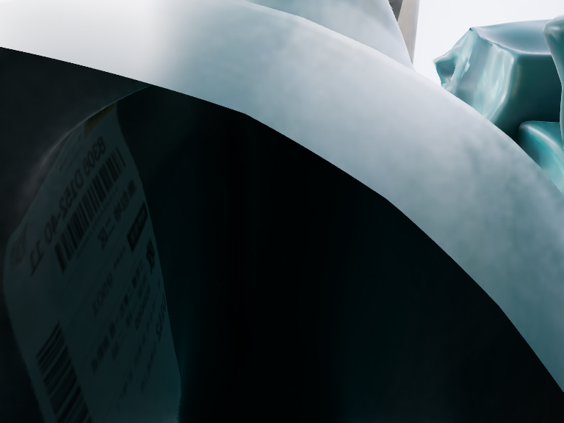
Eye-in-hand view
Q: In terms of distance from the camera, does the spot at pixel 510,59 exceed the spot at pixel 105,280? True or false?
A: true
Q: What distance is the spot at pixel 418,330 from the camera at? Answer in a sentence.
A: It's 12.9cm away.
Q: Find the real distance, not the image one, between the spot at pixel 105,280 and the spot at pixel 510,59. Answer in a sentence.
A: My estimate is 50.6cm.
